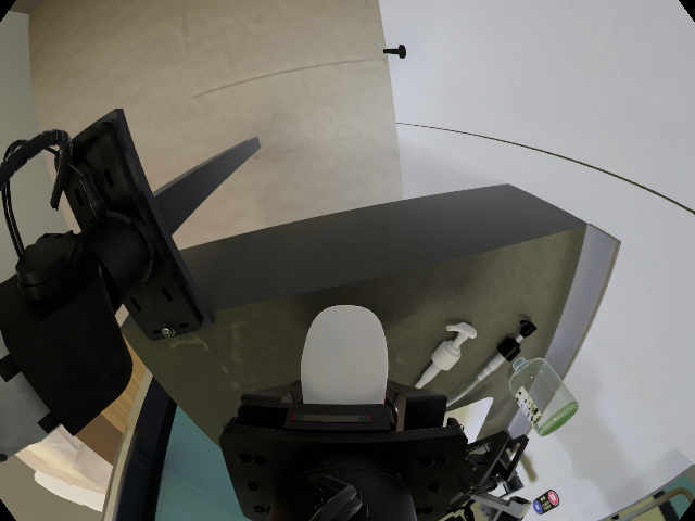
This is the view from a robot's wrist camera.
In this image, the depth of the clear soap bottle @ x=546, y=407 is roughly 283 mm.
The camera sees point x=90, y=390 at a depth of 95 mm.
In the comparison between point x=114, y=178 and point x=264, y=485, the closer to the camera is point x=264, y=485.
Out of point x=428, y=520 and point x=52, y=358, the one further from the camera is point x=428, y=520.
